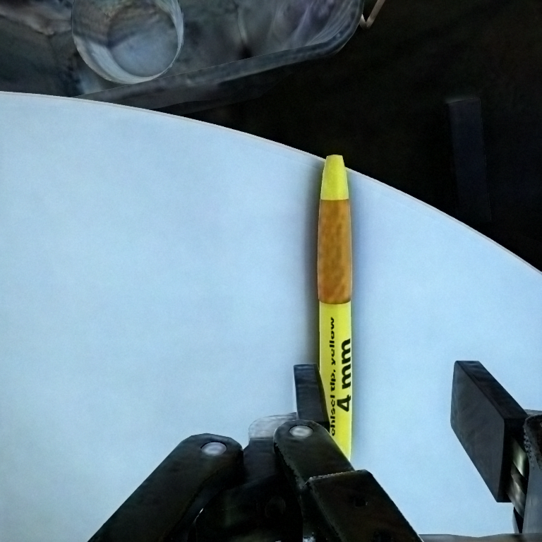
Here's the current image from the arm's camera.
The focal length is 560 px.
Q: Find the distance between pixel (461,318) and the camera.
1. 20.9 cm
2. 13.7 cm
A: 1
Q: Find the depth of the pen at (334,360).
1. 11.6 cm
2. 19.9 cm
A: 2
Q: I need to know which of pixel (181,456) and pixel (219,423) is farther from the camera.
1. pixel (219,423)
2. pixel (181,456)
A: 1
Q: Answer this for the image: pixel (85,528) closer to the camera than pixel (251,513)?
1. No
2. Yes
A: 1
Q: Estimate the distance that separates the pen at (334,360) and pixel (181,456).
1. 20.2 cm
2. 9.7 cm
A: 2
Q: camera to pixel (439,420) distance pls
1. 21.8 cm
2. 4.3 cm
3. 12.7 cm
4. 7.4 cm
A: 1
